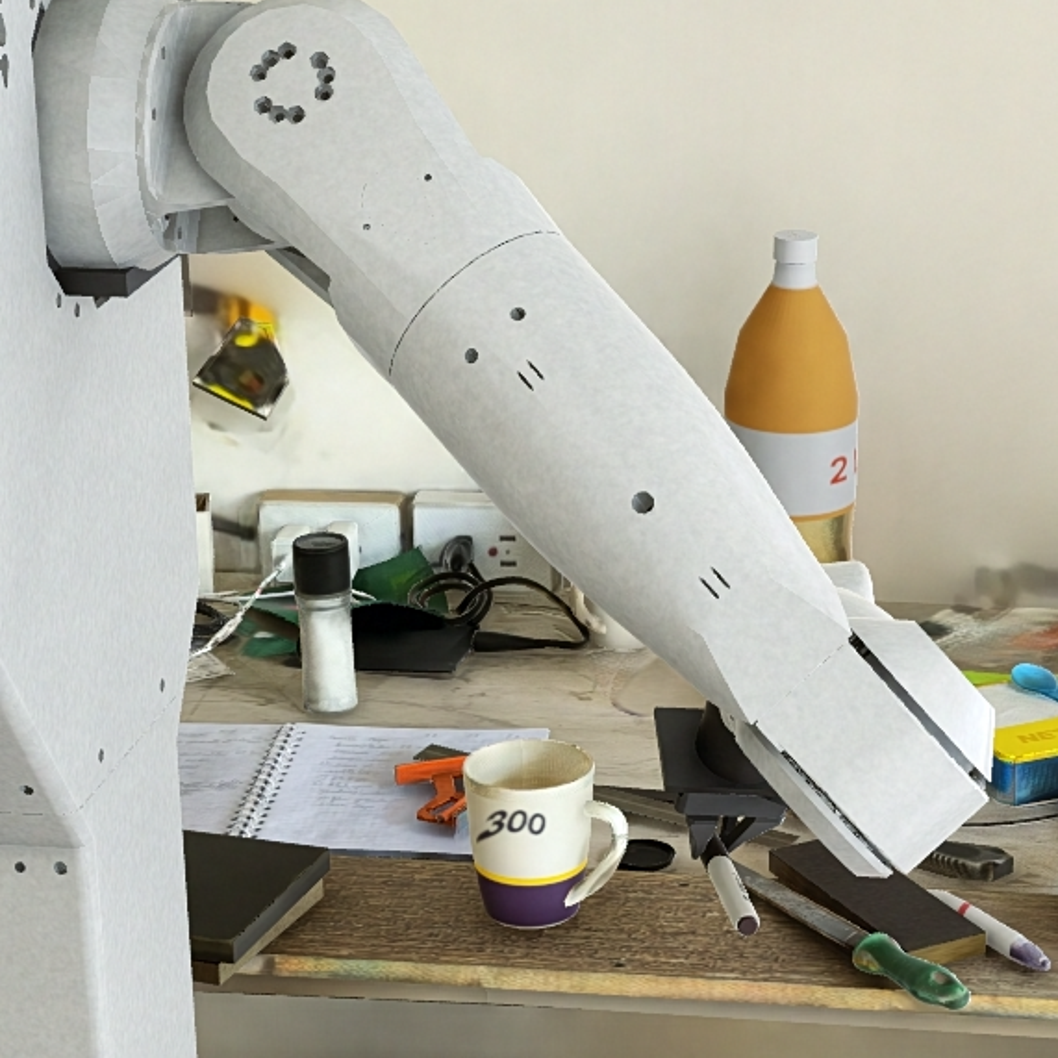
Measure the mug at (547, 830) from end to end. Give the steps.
Physical size ≈ 12.2 cm
Edge pixels: (535, 739), (561, 922)
Apparent size = √((561 − 535)² + (922 − 739)²) = 185 px
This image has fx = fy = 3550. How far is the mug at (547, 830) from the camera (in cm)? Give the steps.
Depth = focal length × physical size ÷ apparent size = 3550 × 12.2 ÷ 185 = 234.1 cm
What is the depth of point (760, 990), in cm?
223.6
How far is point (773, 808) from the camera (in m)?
2.226
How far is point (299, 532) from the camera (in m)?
2.940
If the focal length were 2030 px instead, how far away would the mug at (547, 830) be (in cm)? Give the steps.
Depth = focal length × physical size ÷ apparent size = 2030 × 12.2 ÷ 185 = 133.9 cm
